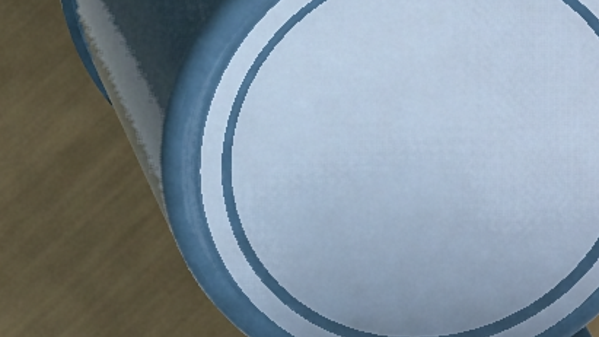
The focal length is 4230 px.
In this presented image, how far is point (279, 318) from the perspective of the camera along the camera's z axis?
1.483 feet

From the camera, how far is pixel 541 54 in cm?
44.6

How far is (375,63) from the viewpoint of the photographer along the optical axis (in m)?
0.443

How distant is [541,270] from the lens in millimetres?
456

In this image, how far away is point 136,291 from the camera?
60.5 cm

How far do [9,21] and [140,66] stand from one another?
0.576ft

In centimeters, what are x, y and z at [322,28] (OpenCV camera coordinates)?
(0.2, -1.5, 44.0)

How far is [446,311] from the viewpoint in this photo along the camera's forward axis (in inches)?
17.95

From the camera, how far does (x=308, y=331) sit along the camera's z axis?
17.85 inches

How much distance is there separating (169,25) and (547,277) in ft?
0.161

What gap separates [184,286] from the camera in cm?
60.5

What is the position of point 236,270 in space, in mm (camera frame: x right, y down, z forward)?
(-7, 11, 449)
